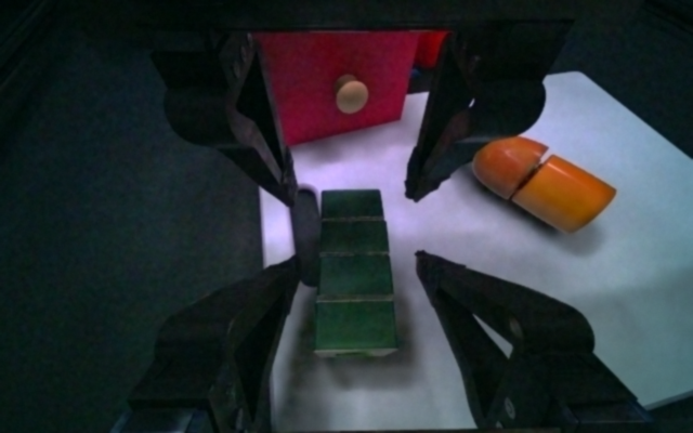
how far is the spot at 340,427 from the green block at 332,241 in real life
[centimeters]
9.0cm
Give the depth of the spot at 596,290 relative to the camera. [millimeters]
164mm
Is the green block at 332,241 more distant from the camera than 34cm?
No
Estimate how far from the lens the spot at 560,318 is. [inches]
2.9in
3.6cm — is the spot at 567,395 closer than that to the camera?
No
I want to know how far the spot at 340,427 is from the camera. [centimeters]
12.8cm
